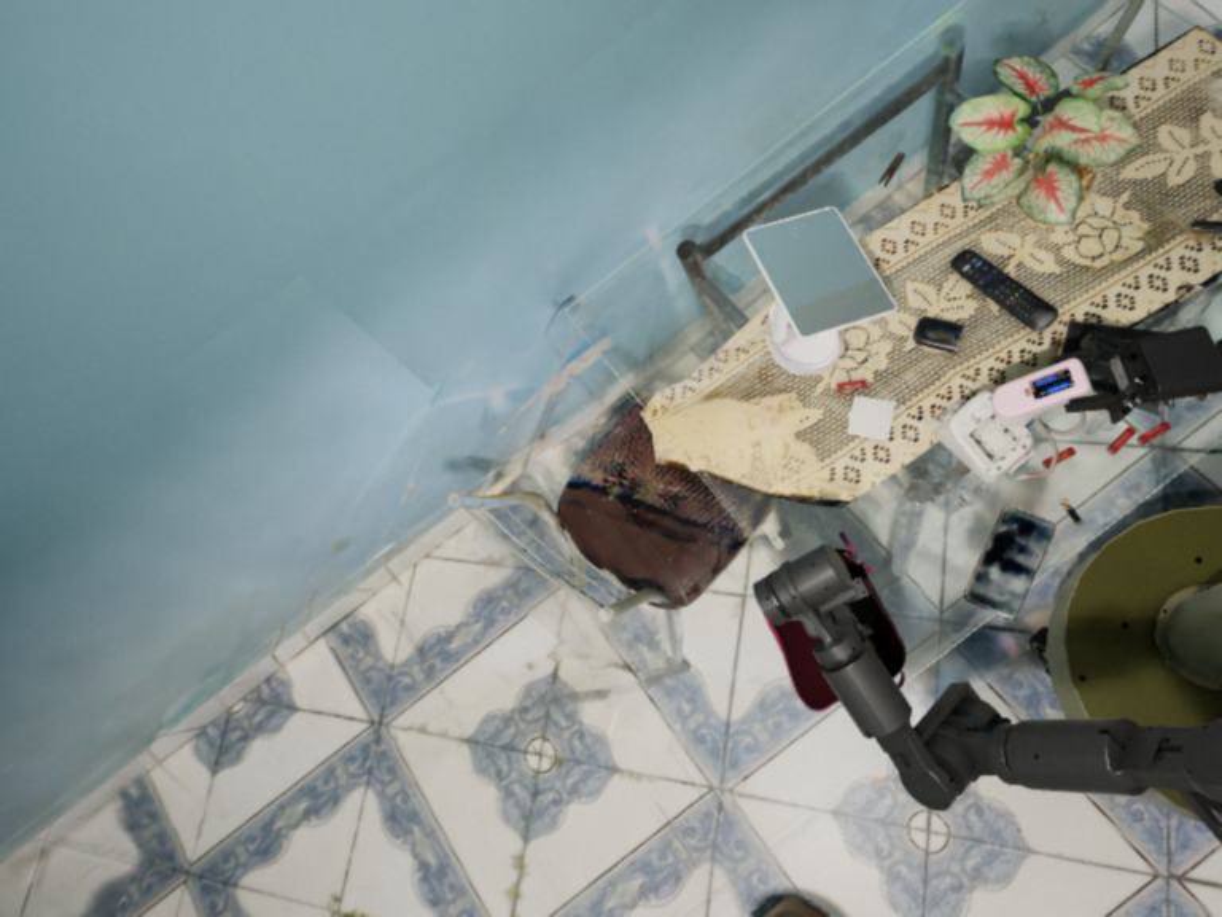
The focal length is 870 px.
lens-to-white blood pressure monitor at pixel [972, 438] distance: 135cm
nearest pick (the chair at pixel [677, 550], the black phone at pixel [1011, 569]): the black phone
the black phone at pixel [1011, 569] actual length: 17cm
